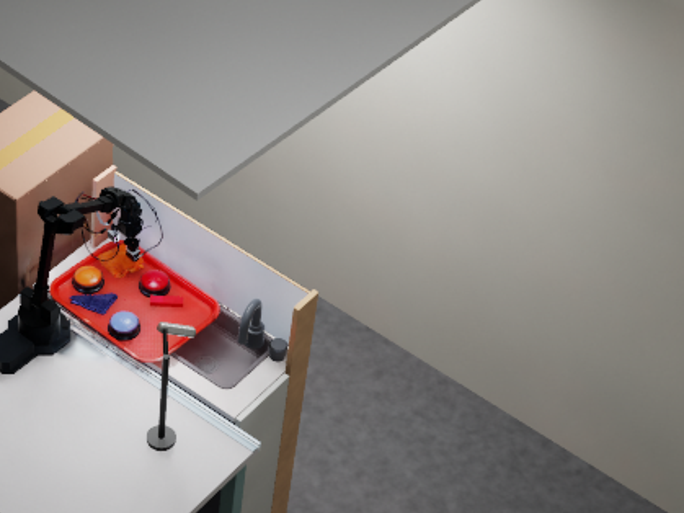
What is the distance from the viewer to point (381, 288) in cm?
541.0

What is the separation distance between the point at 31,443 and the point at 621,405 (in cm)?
175.3

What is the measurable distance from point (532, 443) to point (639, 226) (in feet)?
3.091

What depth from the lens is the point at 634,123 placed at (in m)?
4.450

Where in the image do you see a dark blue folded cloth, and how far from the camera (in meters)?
[95,299], 4.473 meters

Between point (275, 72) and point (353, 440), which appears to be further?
point (353, 440)

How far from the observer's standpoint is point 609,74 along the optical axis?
4.412 meters

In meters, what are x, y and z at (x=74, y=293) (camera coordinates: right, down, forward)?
(-0.676, 0.093, 4.497)

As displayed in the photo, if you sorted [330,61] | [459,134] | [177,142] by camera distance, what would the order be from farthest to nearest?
[459,134] > [330,61] > [177,142]

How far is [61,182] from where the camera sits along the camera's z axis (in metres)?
4.426

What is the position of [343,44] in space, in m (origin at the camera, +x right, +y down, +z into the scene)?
(0.004, -0.465, 3.916)

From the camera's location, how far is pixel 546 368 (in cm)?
514.9

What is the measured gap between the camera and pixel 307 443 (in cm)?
519.9

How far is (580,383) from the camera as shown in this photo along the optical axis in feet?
16.712

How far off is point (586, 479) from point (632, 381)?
16.23 inches

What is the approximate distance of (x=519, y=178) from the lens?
4798 millimetres

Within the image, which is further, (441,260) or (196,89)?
(441,260)

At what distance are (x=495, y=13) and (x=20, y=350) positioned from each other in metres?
1.460
